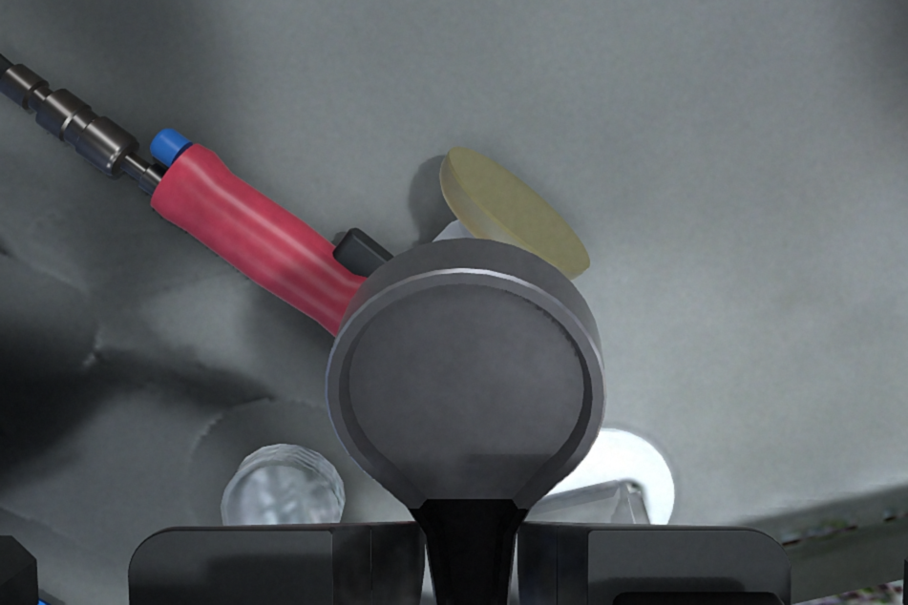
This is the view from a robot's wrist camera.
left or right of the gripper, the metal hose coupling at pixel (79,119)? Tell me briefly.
Looks like left.
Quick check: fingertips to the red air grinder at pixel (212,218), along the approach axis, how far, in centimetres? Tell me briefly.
Roughly 14.4 centimetres ahead of the tips.
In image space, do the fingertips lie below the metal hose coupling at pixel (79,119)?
Yes.
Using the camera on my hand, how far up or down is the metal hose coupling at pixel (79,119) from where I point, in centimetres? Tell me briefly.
The metal hose coupling at pixel (79,119) is 11.5 centimetres up.
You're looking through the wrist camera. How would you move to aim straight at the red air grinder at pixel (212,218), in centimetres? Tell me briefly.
Go 10.9 centimetres to the left and 7.6 centimetres up.
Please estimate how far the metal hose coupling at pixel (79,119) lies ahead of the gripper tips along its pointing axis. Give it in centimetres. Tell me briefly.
It's 14.8 centimetres.
